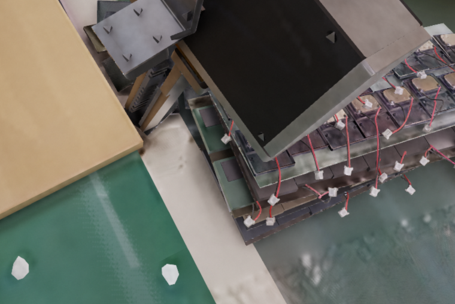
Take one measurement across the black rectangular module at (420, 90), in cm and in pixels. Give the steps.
Physical size: about 3.1 cm
Opposite edges: (410, 78), (439, 114)
Apparent size = sqrt((439 - 410)^2 + (114 - 78)^2) = 46 px
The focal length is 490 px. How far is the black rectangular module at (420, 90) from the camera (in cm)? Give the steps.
Depth = focal length * physical size / apparent size = 490 * 3.1 / 46 = 33.0 cm
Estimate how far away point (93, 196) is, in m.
0.309
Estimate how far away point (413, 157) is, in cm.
31.0
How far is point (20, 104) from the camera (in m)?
0.317
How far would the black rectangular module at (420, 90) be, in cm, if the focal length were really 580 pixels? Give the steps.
Depth = focal length * physical size / apparent size = 580 * 3.1 / 46 = 39.1 cm
